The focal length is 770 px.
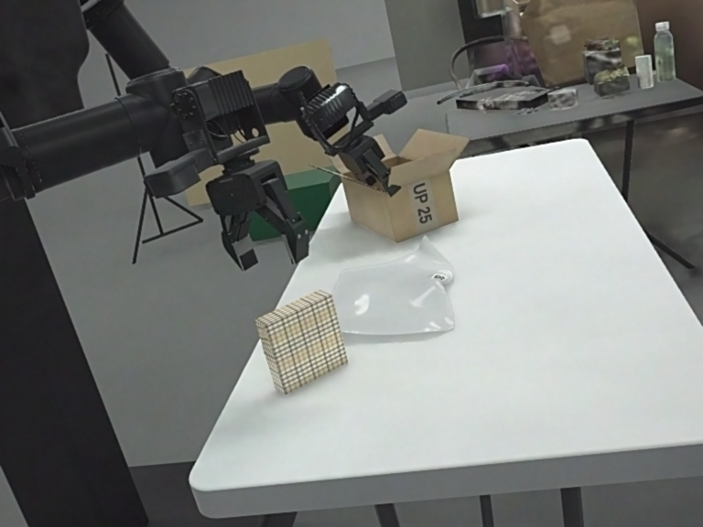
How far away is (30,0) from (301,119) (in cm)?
48.8

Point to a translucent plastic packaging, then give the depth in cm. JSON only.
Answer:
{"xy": [374, 291], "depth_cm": 120.9}

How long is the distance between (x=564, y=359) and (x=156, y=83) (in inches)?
23.12

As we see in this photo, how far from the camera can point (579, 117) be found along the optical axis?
2201 millimetres

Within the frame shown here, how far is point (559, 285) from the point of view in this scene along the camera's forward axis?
3.598 feet

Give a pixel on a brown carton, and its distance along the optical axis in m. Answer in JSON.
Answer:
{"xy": [395, 221], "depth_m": 1.395}

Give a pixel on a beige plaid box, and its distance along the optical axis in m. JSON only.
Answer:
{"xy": [311, 320], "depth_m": 0.976}

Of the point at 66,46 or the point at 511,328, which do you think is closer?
the point at 511,328

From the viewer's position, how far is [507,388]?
2.887 feet

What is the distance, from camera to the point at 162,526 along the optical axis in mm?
1672

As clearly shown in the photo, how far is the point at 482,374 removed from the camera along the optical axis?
0.919 metres

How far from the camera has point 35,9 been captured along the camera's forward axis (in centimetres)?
118.1

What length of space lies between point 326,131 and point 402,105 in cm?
14.6

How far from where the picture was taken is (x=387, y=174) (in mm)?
1369

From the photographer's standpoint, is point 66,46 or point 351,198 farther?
point 351,198

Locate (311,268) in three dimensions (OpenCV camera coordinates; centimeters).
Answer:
(-7.2, 0.9, 138.7)

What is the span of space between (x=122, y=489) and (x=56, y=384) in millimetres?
307

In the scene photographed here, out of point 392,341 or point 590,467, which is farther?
point 392,341

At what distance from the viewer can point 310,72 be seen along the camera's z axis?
1386mm

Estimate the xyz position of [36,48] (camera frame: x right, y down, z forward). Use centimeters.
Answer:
(-48.5, -33.2, 117.8)
